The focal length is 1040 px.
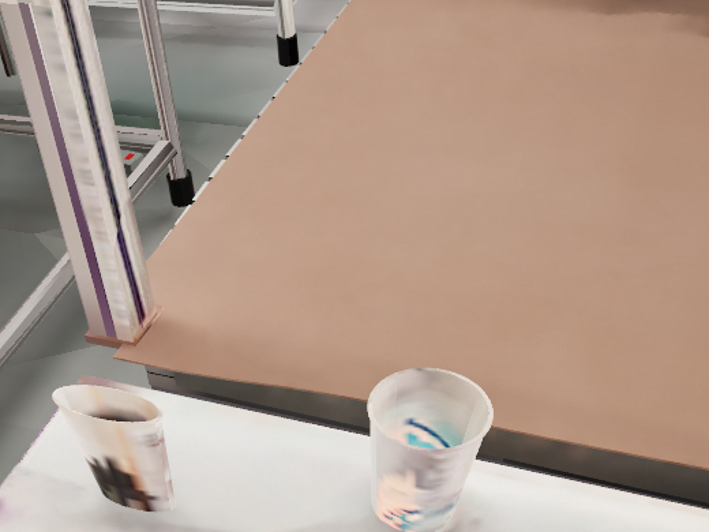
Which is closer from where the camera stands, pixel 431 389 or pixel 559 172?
pixel 431 389

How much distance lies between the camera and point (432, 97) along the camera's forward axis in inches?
42.15

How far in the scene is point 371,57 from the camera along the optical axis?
3.773 ft

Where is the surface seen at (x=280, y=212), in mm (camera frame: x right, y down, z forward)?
(-66, -48, 925)

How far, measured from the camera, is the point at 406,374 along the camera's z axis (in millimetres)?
648

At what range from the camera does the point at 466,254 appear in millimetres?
860

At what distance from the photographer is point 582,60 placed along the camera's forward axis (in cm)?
111.0

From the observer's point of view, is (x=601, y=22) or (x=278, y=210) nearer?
(x=278, y=210)

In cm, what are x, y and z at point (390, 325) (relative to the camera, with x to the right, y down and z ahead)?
(2.7, 4.5, 79.5)

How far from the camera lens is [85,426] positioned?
633 mm

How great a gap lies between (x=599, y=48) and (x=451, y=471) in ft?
2.137

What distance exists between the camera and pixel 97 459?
2.148 feet

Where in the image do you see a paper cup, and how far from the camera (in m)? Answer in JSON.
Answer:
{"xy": [406, 412], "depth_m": 0.666}

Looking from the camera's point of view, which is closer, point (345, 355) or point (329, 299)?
point (345, 355)

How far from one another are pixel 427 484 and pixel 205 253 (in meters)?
0.344

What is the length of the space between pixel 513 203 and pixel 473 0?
0.421 meters

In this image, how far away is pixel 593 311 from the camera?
2.610 ft

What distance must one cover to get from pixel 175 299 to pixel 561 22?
1.930 ft
